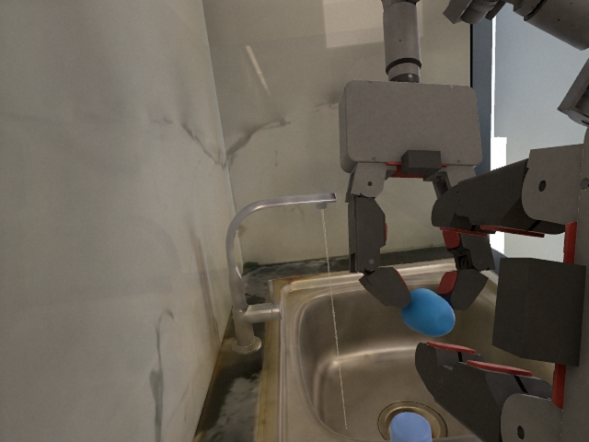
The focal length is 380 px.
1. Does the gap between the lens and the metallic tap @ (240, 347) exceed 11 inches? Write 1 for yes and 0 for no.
1
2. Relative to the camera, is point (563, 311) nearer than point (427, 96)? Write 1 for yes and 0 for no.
1
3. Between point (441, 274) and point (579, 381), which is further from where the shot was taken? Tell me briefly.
Probably point (441, 274).
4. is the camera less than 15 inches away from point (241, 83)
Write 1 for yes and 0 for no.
0
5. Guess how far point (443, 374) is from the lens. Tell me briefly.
About 10.7 inches.
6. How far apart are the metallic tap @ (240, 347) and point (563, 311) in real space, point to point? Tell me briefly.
Roughly 19.9 inches.
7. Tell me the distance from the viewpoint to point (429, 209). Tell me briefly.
The depth is 36.6 inches.
